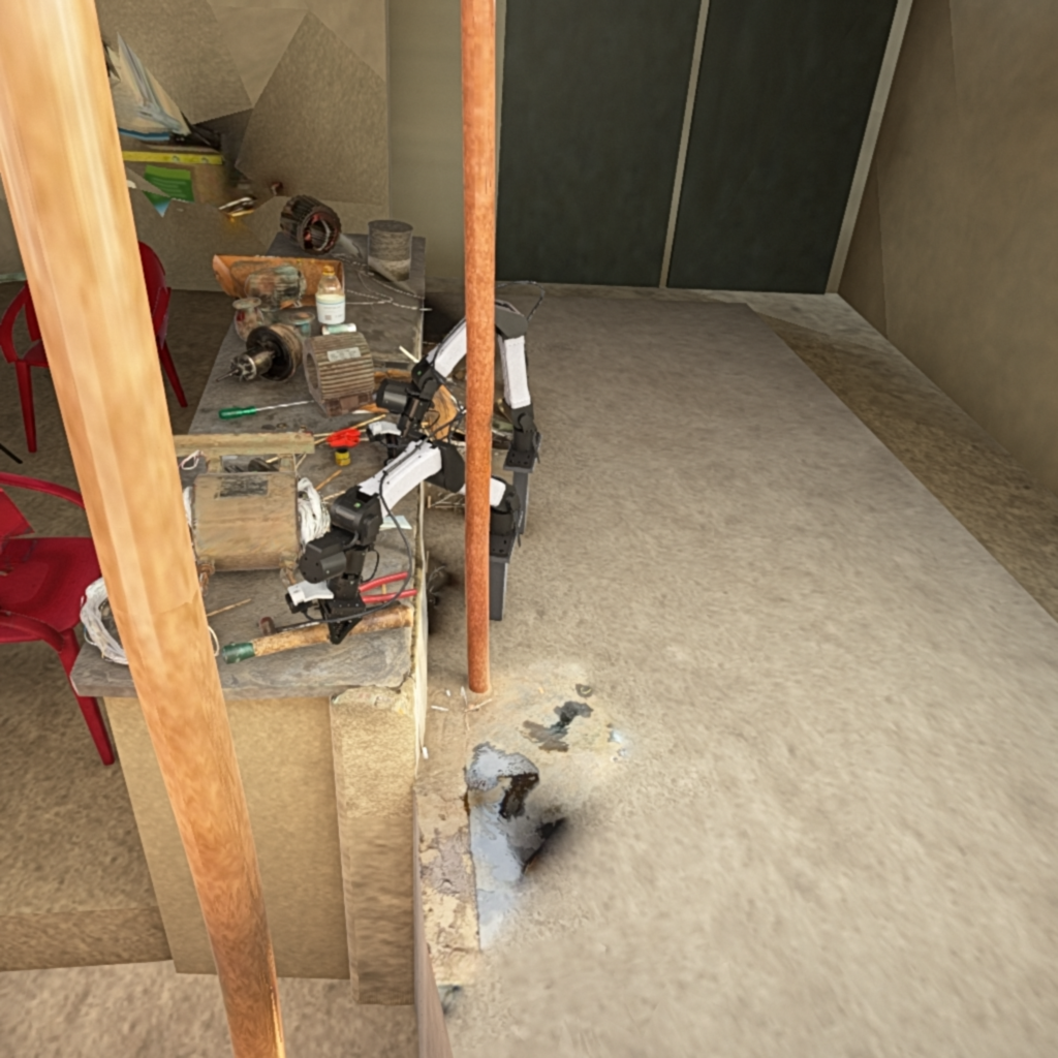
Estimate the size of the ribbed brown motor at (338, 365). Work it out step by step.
Physical span ~ 27.3 cm
Endpoints: (330, 325), (348, 413)
Span in the image = sqrt((348 - 330)**2 + (413 - 325)**2) = 90 px
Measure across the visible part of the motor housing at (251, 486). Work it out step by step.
Physical span ~ 30.5 cm
Endpoints: (242, 432), (267, 569)
Span in the image = sqrt((267 - 242)**2 + (569 - 432)**2) = 139 px
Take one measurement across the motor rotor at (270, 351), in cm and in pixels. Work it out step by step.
Physical span ~ 17.6 cm
Endpoints: (248, 335), (294, 368)
Span in the image = sqrt((294 - 248)**2 + (368 - 335)**2) = 57 px
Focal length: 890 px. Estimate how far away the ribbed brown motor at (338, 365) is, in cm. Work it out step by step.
Distance = focal length * physical span / span in the image = 890 * 27.3 / 90 = 270.0 cm
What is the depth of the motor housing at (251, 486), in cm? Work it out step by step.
Distance = focal length * physical span / span in the image = 890 * 30.5 / 139 = 195.3 cm
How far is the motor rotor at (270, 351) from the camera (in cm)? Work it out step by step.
Distance = focal length * physical span / span in the image = 890 * 17.6 / 57 = 274.8 cm
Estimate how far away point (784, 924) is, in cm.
155.4
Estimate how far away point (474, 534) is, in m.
1.746
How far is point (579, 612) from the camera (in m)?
2.268
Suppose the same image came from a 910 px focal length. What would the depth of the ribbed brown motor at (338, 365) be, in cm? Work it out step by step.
Distance = focal length * physical span / span in the image = 910 * 27.3 / 90 = 276.0 cm
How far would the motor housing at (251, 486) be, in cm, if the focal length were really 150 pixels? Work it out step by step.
Distance = focal length * physical span / span in the image = 150 * 30.5 / 139 = 32.9 cm
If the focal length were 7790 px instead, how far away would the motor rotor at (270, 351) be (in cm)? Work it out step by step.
Distance = focal length * physical span / span in the image = 7790 * 17.6 / 57 = 2405.3 cm
